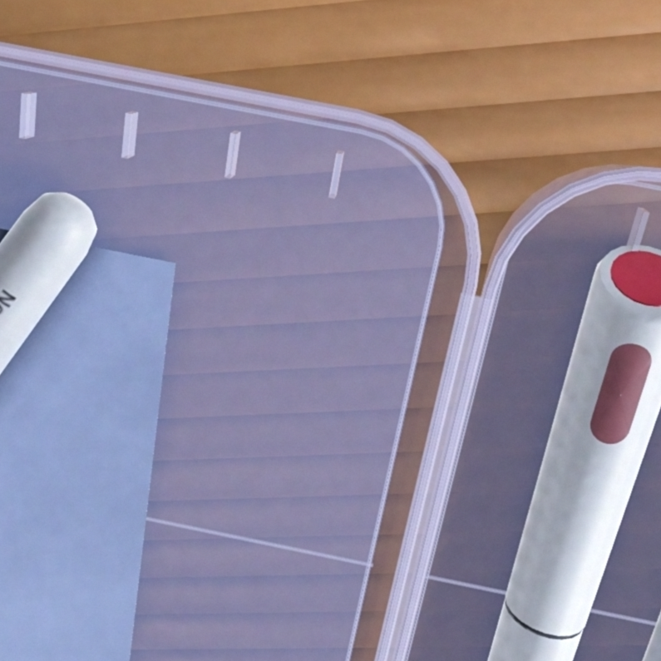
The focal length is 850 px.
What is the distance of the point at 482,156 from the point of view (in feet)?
0.376

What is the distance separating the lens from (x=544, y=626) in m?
0.121

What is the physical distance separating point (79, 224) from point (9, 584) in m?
0.068

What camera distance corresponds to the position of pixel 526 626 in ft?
0.403

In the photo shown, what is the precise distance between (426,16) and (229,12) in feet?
0.085

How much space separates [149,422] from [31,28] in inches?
2.31

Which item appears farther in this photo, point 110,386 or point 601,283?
point 110,386

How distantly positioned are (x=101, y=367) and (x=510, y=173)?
0.066m

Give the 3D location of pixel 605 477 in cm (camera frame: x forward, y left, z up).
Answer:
(11.2, -3.6, -1.9)

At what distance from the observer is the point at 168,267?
0.400 ft

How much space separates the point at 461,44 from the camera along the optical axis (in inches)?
4.33

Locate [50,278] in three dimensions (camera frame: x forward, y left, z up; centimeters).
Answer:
(11.4, 3.7, 0.7)

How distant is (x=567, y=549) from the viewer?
11.6 centimetres

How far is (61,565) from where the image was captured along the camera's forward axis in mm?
141

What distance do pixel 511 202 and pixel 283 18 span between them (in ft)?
0.129

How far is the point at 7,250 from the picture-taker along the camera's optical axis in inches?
4.42

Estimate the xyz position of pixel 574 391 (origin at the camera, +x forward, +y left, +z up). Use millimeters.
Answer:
(112, -32, -8)

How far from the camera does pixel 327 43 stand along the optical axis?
0.366ft
